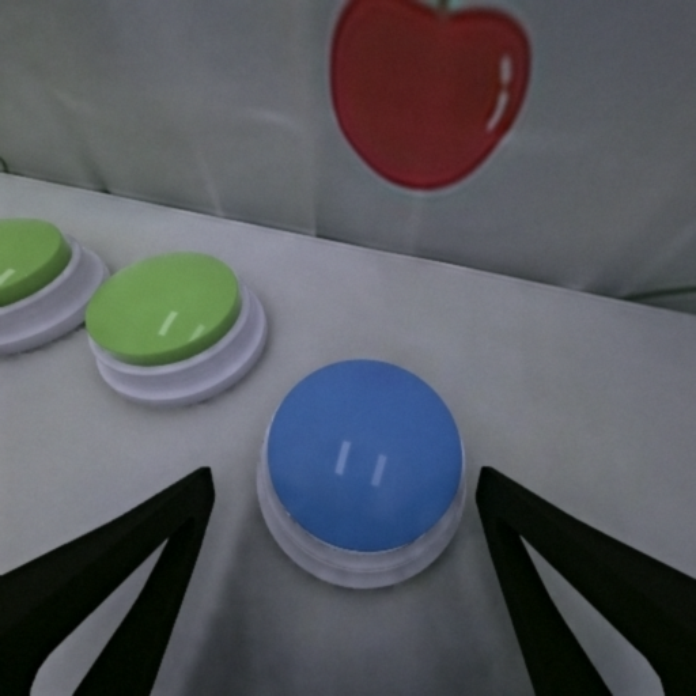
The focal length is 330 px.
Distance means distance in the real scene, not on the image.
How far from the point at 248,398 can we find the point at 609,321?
21.9 centimetres

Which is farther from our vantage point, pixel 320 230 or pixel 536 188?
pixel 320 230

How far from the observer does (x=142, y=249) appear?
23.6 cm

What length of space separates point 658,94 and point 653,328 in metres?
0.124

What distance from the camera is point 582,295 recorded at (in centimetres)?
21.4

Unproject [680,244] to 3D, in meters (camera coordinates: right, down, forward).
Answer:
(0.189, -0.059, 0.185)

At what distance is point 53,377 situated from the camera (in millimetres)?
171

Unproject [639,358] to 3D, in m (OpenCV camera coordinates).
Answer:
(0.165, 0.006, 0.185)

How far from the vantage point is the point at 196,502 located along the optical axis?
0.320 ft

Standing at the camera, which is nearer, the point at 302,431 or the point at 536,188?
the point at 302,431

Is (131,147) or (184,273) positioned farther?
(131,147)

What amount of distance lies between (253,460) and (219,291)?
81 millimetres

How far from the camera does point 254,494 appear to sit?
0.456ft

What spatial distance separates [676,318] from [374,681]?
253 mm

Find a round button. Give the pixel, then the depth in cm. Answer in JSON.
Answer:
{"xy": [320, 473], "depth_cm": 10.5}

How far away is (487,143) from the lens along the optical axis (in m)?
0.177

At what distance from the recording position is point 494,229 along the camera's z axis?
21.3 cm

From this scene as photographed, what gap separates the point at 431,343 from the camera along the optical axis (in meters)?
0.189
